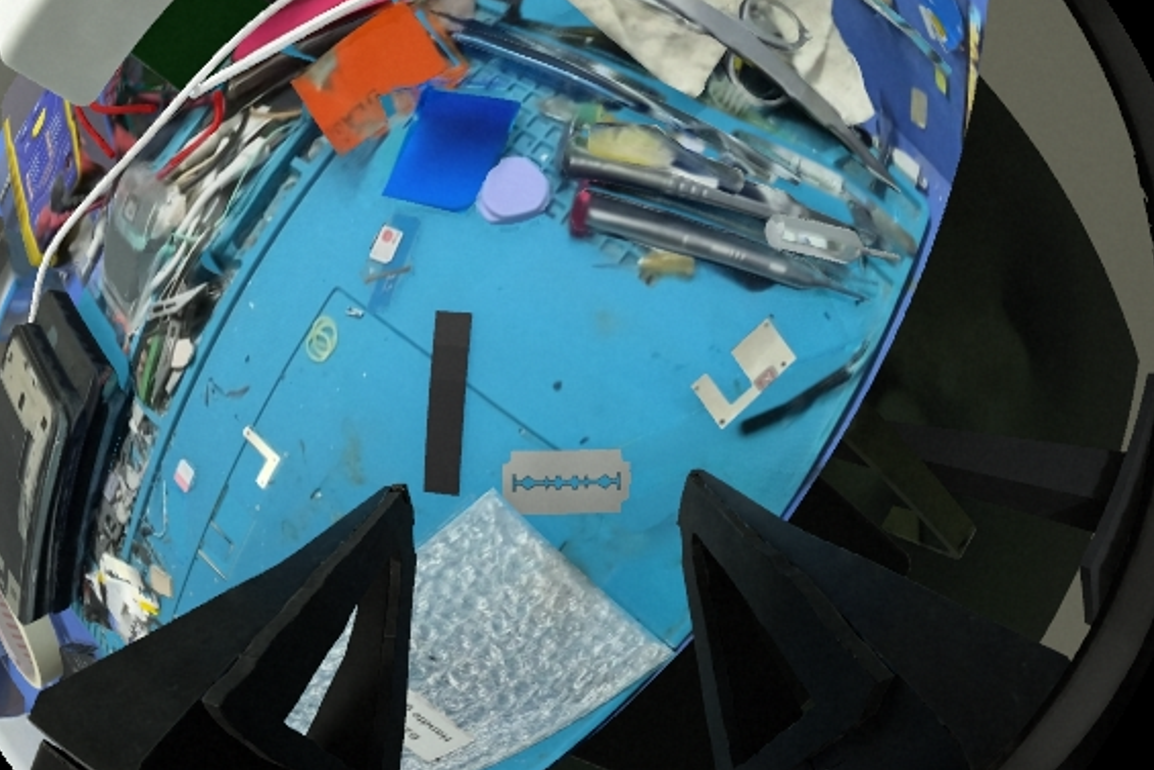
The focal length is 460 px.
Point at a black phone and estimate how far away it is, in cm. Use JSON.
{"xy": [80, 356], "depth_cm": 12.2}
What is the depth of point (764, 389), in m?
0.146
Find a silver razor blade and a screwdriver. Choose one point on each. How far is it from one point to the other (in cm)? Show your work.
Silver razor blade: at (564, 497), depth ≈ 14.6 cm
Screwdriver: at (644, 221), depth ≈ 13.6 cm
Difference in the image plane ≈ 9.1 cm
Depth difference = 14.6 − 13.6 = 1.0 cm
Distance = √(difference in the image plane² + depth difference²) = √(9.1² + 1.0²) = 9.2 cm
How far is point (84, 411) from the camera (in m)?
0.121
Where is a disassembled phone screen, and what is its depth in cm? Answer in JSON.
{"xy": [29, 393], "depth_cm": 10.7}
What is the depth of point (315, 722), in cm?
6.1
